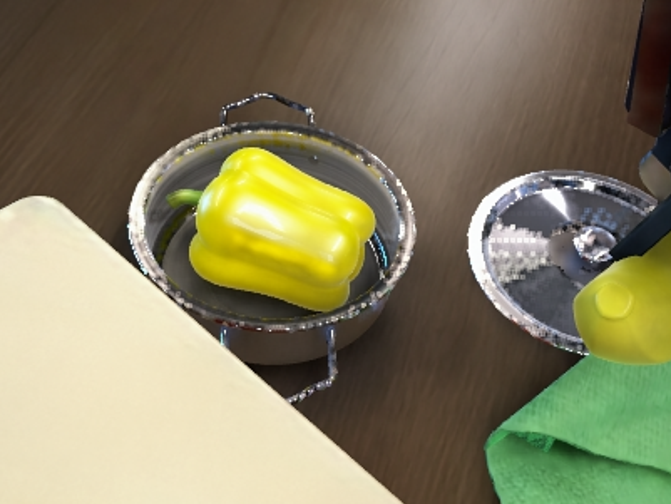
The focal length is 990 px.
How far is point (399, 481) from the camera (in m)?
0.322
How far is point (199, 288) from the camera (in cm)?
36.0
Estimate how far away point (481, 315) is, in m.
0.371
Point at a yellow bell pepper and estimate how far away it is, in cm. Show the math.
Position in the image: (273, 246)
Opposite edges: (184, 189), (356, 275)
Size in pixels = √((356 - 184)² + (275 - 189)²) = 192 px
Physical size ≈ 7.0 cm
Distance from the camera = focal length × physical size / size in pixels = 990 × 7.0 / 192 = 36.1 cm
